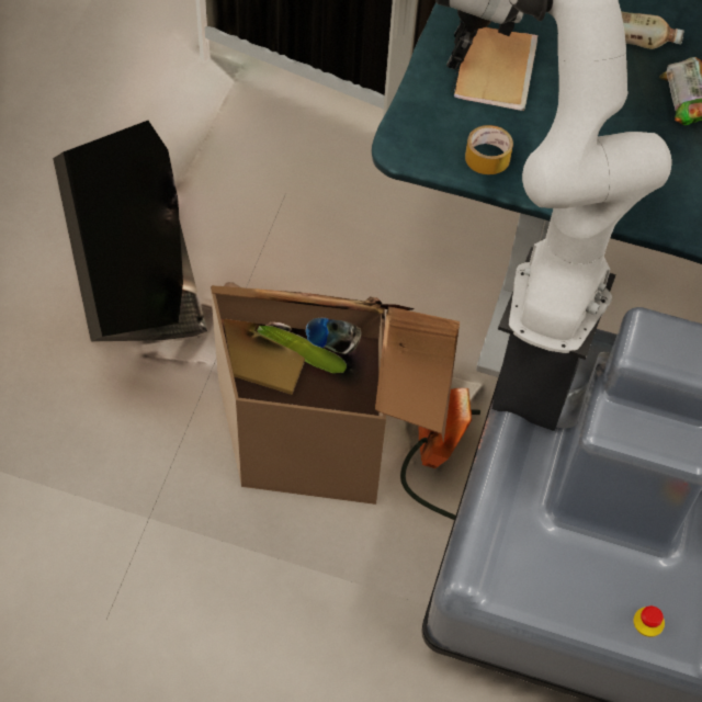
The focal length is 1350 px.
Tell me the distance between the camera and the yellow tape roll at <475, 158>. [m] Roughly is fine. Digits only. 2.7
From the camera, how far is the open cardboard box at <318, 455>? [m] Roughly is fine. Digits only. 3.0
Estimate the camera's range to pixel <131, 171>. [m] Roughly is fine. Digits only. 3.6
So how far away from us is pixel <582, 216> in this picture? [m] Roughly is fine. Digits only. 2.4
